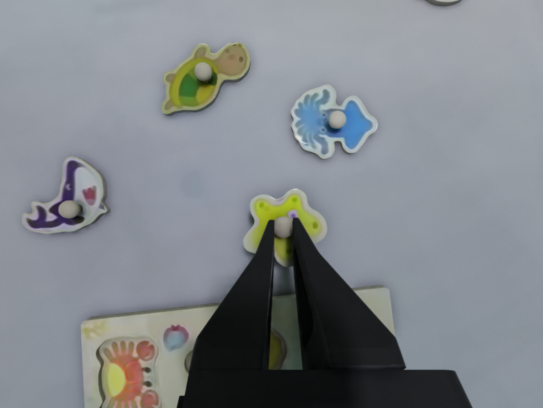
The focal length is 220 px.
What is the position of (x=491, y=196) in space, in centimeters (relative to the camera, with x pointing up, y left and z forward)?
(0.6, -16.9, 16.9)

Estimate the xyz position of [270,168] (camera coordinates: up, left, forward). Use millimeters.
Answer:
(28, 0, 170)

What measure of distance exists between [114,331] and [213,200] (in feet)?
0.381

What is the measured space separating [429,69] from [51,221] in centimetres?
31.1

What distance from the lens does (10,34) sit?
0.564 feet

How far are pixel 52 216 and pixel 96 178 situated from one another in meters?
0.042

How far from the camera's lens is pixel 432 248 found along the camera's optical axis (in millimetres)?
169

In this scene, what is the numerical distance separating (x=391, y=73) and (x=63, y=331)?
0.316 m

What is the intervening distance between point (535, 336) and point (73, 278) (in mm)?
348

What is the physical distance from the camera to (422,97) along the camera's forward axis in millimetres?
170

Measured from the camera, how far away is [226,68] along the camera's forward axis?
0.167m

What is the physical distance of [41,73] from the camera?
0.563 feet

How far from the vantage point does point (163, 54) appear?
17.1 cm

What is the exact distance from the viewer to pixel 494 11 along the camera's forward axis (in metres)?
0.170

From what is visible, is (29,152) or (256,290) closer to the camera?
(256,290)

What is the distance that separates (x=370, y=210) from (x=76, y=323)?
0.235 metres

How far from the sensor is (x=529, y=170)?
0.553 feet

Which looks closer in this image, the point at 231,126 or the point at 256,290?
the point at 256,290

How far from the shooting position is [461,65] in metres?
0.170

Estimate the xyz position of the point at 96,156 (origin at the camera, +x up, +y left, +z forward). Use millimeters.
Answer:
(37, 134, 171)
